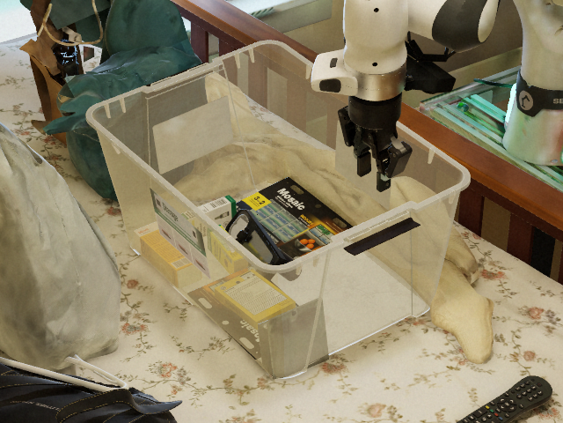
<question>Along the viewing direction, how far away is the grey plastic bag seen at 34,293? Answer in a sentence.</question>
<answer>In this image, the depth of the grey plastic bag seen at 34,293 is roughly 2.40 metres.</answer>
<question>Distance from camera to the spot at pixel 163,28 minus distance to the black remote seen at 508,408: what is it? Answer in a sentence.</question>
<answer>The extra depth of the spot at pixel 163,28 over the black remote seen at 508,408 is 0.42 metres.</answer>
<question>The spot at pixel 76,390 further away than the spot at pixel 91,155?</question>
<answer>no</answer>
